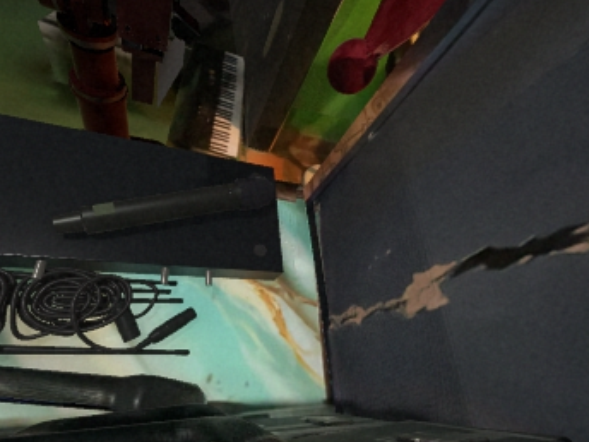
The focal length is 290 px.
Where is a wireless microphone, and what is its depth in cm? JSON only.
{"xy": [95, 220], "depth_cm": 36.9}
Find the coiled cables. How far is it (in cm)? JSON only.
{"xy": [112, 283], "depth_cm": 39.5}
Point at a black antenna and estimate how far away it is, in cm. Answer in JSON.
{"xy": [53, 352], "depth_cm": 35.1}
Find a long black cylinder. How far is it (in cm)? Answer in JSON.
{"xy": [65, 389], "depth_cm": 32.1}
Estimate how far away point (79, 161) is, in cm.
43.1
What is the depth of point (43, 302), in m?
0.363
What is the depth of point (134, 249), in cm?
40.4
